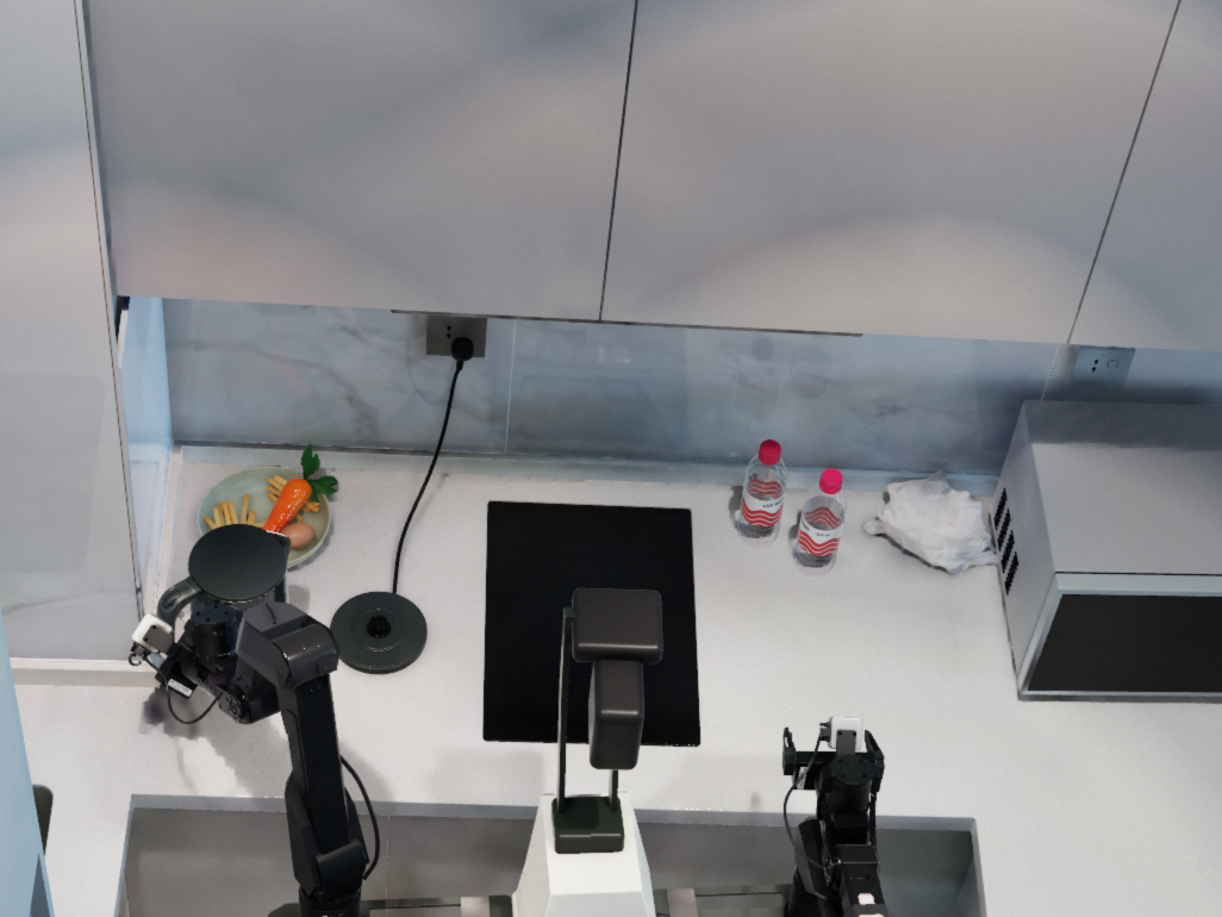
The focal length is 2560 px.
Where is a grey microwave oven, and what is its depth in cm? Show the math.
Position in the image: (1148, 531)
Opposite edges: (1173, 695), (1175, 405)
Span in pixels = sqrt((1175 - 1173)**2 + (695 - 405)**2) = 290 px
Actual span ~ 43.0 cm
Distance = focal length * actual span / span in pixels = 2560 * 43.0 / 290 = 379.6 cm
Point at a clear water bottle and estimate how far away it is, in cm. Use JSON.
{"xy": [817, 538], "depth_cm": 382.1}
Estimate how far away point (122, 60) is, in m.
2.839
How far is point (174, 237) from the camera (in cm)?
305.9
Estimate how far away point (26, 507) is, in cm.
332.2
